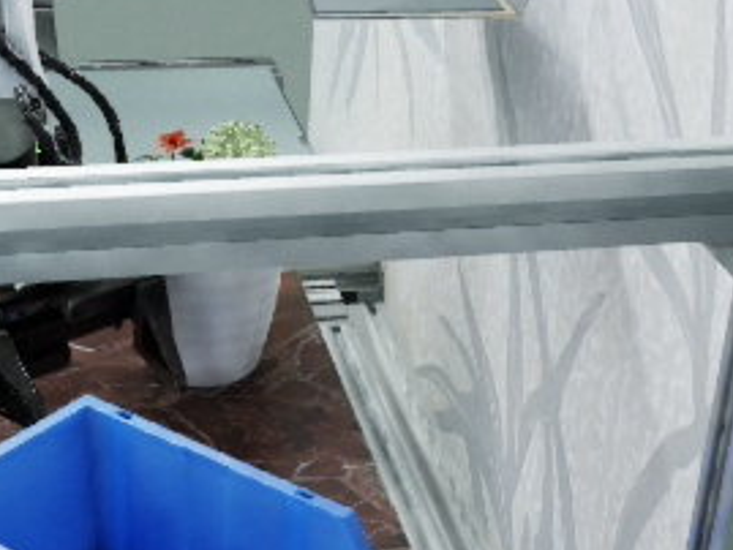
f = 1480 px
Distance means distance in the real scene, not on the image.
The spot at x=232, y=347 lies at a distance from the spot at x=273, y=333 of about 112 mm.
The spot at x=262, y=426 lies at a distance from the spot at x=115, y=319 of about 138 mm.
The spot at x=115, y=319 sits 1046 mm from the camera.
